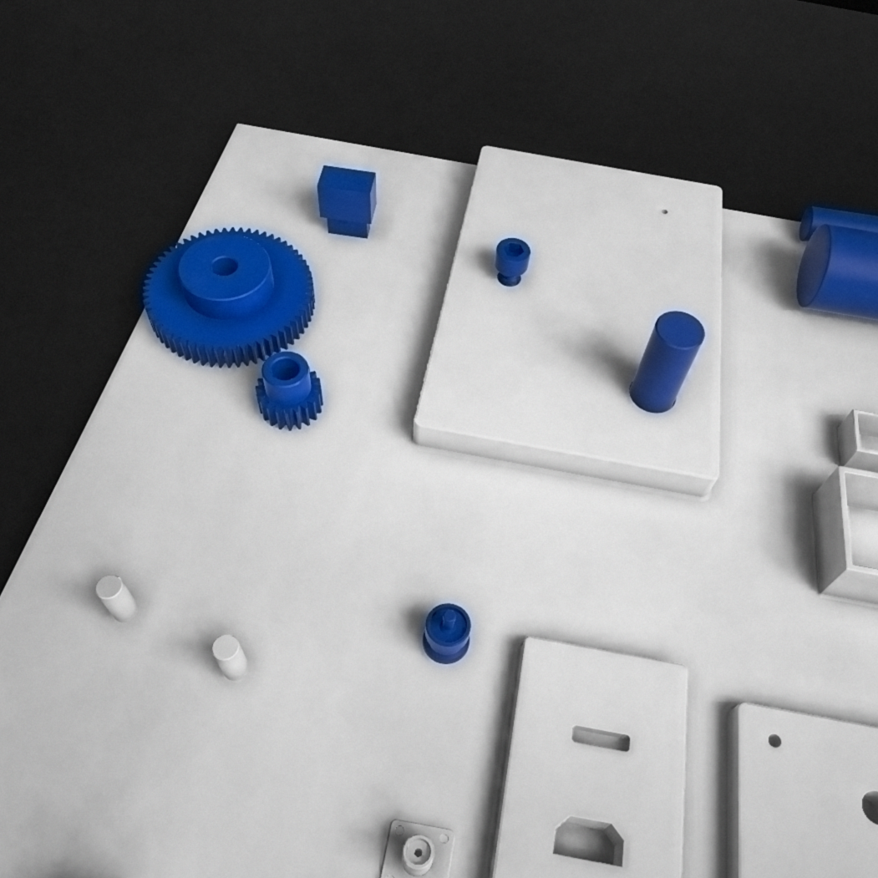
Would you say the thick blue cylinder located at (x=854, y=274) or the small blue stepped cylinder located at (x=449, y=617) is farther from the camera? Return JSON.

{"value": "thick blue cylinder"}

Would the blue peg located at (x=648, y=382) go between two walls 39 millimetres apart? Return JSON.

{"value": true}

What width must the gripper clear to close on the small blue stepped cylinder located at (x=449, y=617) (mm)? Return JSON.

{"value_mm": 14}

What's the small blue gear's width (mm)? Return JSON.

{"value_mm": 22}

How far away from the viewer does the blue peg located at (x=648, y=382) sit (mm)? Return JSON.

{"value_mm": 290}

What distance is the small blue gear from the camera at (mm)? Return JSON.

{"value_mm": 293}

